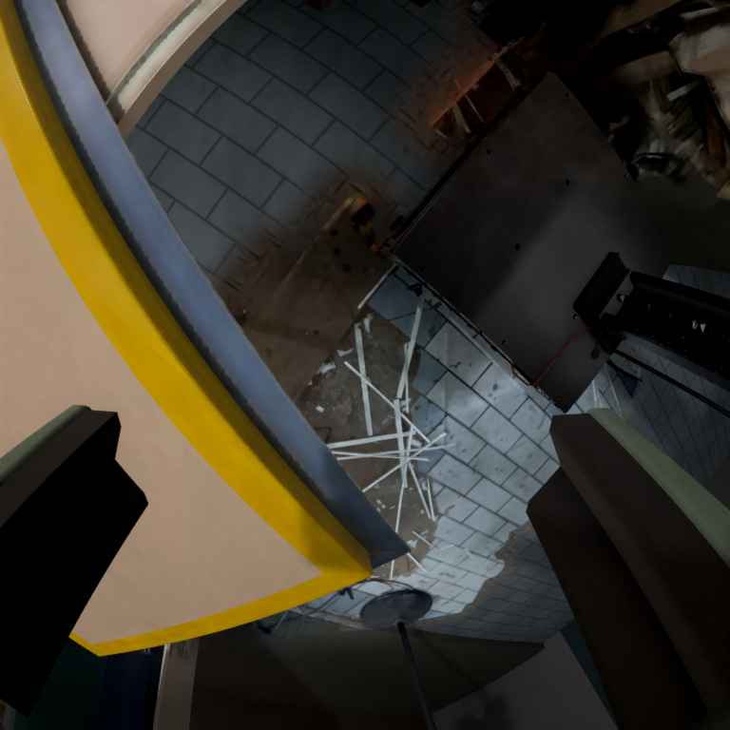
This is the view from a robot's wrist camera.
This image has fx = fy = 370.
1. Find the distance between the spot at <438, 283> and the camera.
(1) 137.5 cm
(2) 64.3 cm
(3) 30.0 cm
(2) 64.3 cm
2. If I'm looking through this camera, how far away is the white strips near <397, 435>?
(1) 54.5 cm
(2) 115.3 cm
(3) 12.2 cm
(4) 25.8 cm
(2) 115.3 cm
3. Could you check if the spot at <92, 423> is closer to the camera than 12 cm?
(1) No
(2) Yes
(2) Yes
4. Depth estimate for the spot at <125, 223>, please.
(1) 18.3 cm
(2) 32.2 cm
(3) 10.4 cm
(4) 56.5 cm
(3) 10.4 cm
